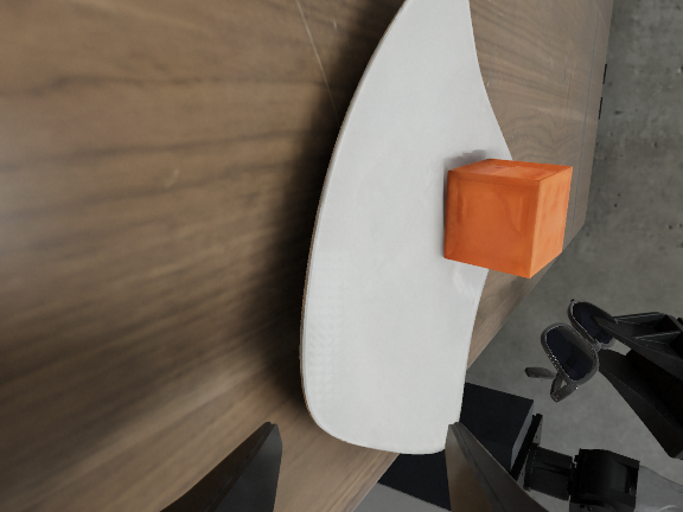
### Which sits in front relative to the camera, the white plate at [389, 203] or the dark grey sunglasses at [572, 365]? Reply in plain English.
The white plate, by the look of it.

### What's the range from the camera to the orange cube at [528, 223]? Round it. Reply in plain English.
Depth: 0.26 m.

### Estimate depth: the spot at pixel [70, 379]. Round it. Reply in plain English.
0.12 m or so.

